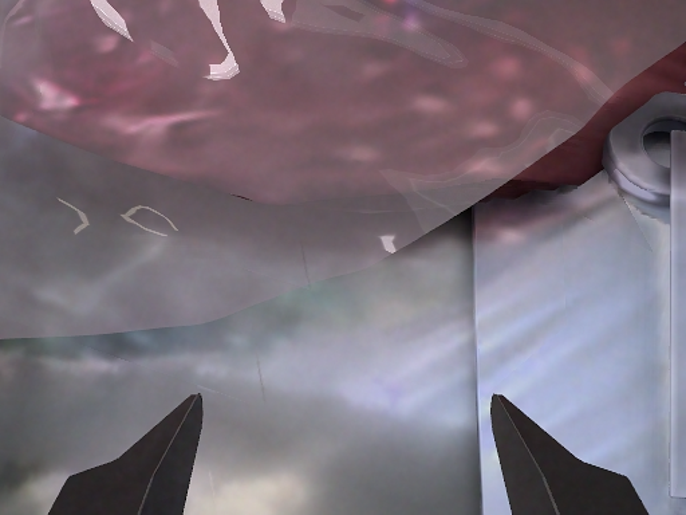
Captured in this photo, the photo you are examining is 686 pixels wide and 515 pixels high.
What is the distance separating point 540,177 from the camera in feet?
0.909

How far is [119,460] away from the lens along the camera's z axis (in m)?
0.108

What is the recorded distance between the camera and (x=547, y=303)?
282 mm

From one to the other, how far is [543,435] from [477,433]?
0.543 ft

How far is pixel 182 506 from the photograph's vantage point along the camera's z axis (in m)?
0.123

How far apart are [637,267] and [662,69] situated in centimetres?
7.7

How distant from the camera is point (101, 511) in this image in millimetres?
97

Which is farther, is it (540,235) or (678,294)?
(540,235)

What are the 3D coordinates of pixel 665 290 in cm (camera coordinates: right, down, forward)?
(12.2, 1.2, 28.0)

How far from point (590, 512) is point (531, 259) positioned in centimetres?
19.7

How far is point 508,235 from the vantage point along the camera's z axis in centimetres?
28.9

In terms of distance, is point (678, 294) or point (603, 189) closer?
point (678, 294)

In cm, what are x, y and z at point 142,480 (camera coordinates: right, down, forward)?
(-2.8, 3.1, 10.3)

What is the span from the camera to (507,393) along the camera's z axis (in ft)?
0.905

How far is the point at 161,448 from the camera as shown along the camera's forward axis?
11.2cm

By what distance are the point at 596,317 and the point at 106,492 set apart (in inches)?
8.69

